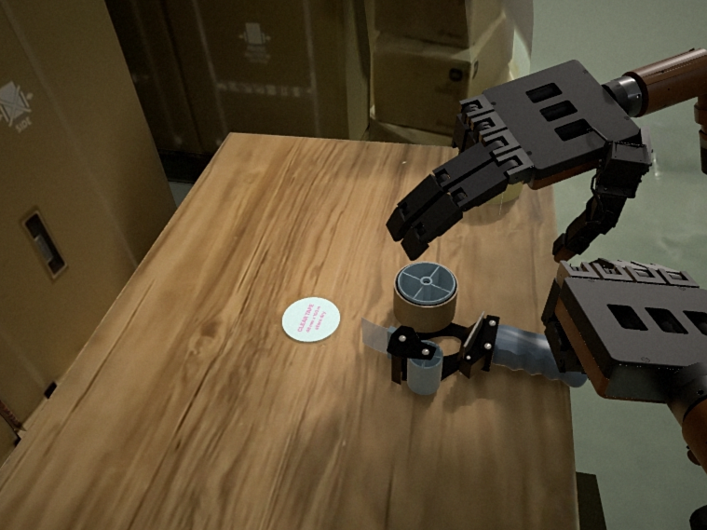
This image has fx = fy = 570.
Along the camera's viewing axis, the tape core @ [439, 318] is 0.70 meters out.
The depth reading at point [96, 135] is 1.41 meters.
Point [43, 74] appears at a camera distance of 1.22 meters.
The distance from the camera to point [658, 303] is 0.46 meters.
